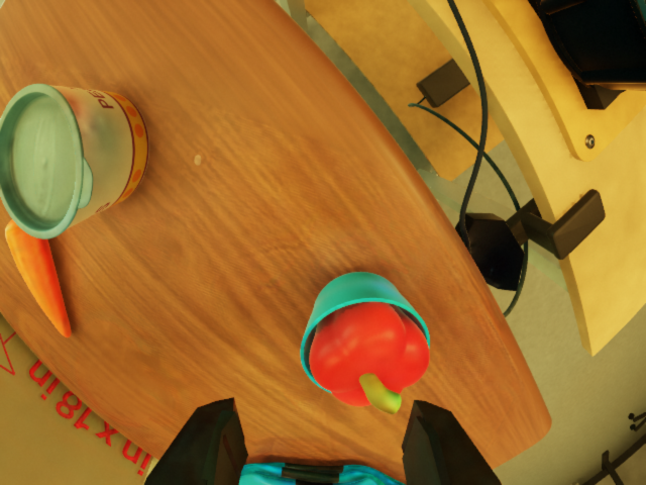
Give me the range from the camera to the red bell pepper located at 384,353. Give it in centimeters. About 10.8 cm.
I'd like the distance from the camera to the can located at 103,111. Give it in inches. Its depth is about 3.9 in.
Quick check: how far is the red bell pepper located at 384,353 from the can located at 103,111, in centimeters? Looks like 14.6 cm.
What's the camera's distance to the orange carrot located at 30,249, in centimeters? That's 13.3 cm.
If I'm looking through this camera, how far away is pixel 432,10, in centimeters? Depth: 12.3 cm.
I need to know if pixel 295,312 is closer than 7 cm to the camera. no
